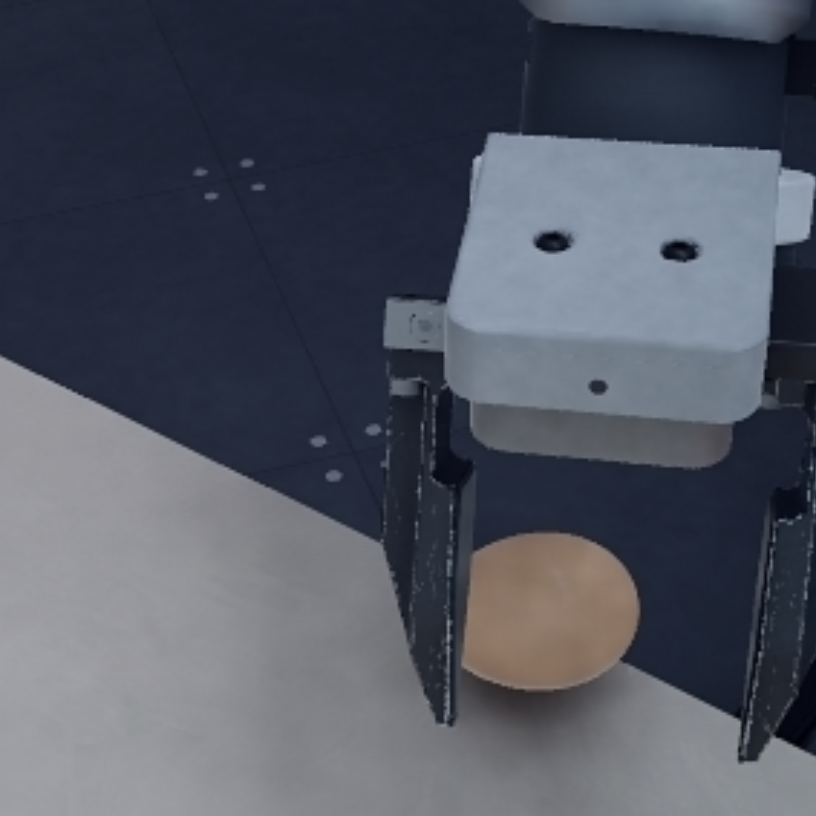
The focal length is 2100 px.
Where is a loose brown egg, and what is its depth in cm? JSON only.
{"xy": [543, 632], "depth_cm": 50.7}
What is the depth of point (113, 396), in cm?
198.4
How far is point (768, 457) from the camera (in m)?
1.844
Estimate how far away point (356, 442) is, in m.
1.903
